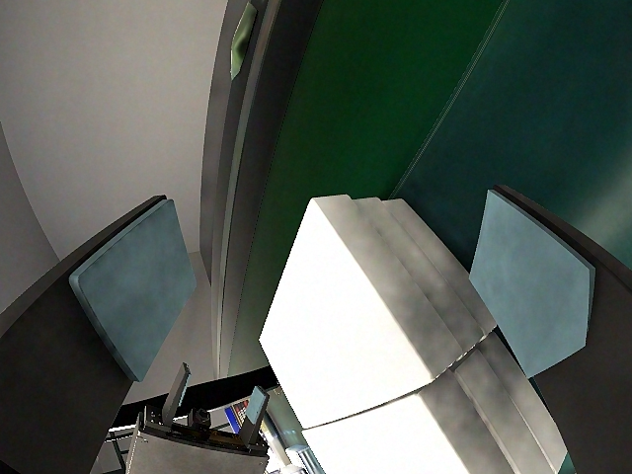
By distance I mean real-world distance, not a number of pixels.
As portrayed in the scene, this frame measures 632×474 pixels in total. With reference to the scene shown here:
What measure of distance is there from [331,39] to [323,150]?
0.11 metres

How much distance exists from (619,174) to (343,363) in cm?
17.4

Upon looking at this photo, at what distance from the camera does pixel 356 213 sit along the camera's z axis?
0.15 meters

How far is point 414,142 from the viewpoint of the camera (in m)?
0.17

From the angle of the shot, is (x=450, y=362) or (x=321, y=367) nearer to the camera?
(x=450, y=362)

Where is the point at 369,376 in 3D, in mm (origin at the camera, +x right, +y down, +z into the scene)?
(27, 70, 127)

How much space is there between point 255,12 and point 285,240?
0.35 meters

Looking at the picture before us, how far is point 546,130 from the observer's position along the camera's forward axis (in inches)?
3.83

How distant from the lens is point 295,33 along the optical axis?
260mm

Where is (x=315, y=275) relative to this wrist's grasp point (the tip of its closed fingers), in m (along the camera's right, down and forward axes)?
(-0.004, 0.020, 0.083)

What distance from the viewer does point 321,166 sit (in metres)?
0.27

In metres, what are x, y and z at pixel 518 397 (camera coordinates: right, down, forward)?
(0.112, 0.089, 0.108)

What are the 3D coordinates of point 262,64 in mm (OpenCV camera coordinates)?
(-76, -243, 338)

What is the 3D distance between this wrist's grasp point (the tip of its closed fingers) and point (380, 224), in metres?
0.09

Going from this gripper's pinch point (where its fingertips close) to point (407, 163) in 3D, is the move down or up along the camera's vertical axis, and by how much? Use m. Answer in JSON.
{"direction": "up", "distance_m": 0.052}

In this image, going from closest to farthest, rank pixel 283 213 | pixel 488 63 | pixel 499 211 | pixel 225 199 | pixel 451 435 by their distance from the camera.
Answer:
1. pixel 499 211
2. pixel 451 435
3. pixel 488 63
4. pixel 283 213
5. pixel 225 199

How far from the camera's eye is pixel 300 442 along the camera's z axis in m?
0.49

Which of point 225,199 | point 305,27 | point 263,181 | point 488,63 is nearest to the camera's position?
point 488,63

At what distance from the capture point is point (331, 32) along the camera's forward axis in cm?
21.3

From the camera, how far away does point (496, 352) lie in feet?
0.42

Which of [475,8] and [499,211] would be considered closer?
[499,211]

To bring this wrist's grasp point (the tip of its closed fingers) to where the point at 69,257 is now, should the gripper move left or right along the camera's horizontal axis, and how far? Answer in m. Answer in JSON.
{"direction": "left", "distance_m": 0.051}

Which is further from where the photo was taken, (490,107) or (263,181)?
(263,181)

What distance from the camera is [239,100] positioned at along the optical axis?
0.43 meters

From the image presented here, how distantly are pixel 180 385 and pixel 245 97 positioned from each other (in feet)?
1.34

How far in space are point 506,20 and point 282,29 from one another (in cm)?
27.5

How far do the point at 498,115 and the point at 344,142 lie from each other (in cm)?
13.7
